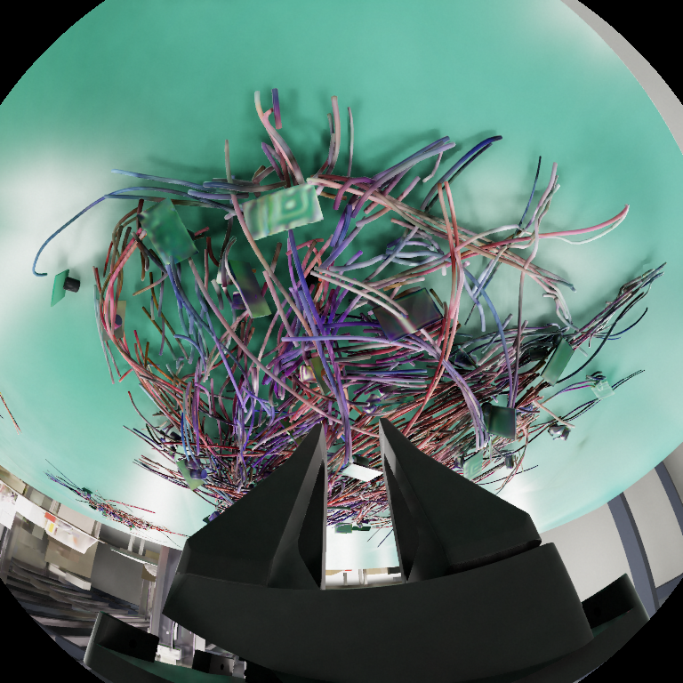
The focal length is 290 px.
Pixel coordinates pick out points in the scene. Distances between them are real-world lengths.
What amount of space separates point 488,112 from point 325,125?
6.0 centimetres

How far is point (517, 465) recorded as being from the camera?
0.680 feet

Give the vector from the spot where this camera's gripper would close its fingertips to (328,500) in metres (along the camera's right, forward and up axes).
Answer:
(-0.013, 0.049, -0.064)

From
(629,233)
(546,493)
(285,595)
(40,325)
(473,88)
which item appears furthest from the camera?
(546,493)

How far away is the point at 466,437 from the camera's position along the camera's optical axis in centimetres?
15.1

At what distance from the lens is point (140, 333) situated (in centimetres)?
12.6

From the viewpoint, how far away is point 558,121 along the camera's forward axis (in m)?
0.07

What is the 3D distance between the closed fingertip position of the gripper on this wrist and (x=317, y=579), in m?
0.06

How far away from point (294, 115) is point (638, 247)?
19.9cm

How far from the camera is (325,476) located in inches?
3.91

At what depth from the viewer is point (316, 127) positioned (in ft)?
0.25

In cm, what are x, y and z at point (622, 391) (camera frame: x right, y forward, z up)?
(29.5, 19.4, -5.3)

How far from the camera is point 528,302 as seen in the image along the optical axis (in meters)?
0.12

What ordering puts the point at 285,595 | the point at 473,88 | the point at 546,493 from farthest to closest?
1. the point at 546,493
2. the point at 473,88
3. the point at 285,595

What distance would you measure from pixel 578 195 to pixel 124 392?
0.29 m

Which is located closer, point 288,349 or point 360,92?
point 360,92

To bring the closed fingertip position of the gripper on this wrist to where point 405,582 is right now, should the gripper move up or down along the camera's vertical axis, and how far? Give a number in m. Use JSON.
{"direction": "down", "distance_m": 0.042}

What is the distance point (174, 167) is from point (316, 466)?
0.12m

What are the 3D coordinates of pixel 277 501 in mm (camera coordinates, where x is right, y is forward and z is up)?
(-15, 56, -36)

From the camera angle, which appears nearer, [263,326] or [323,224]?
[323,224]

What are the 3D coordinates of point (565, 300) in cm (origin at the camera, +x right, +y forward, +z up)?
(12.4, 12.4, 2.3)

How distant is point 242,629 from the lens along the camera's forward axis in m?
0.03

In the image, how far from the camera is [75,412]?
17.5cm

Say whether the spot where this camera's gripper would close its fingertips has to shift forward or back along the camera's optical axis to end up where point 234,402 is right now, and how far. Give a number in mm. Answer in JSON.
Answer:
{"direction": "forward", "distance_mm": 34}

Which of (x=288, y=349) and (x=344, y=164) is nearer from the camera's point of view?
(x=344, y=164)

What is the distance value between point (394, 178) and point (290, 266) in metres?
0.05

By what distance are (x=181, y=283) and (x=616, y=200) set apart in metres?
0.22
